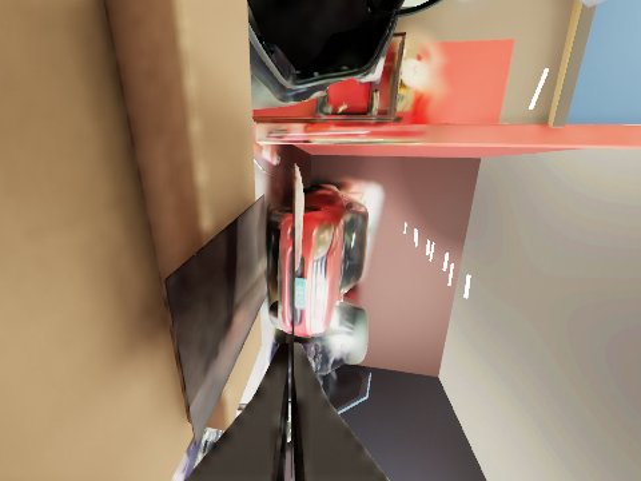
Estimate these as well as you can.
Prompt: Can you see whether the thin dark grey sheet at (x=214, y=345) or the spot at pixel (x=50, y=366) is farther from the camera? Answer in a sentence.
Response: That would be the thin dark grey sheet at (x=214, y=345).

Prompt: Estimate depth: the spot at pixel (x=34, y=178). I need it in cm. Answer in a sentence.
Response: Its depth is about 7.0 cm.

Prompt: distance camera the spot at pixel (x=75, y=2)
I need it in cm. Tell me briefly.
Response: Roughly 7.9 cm.

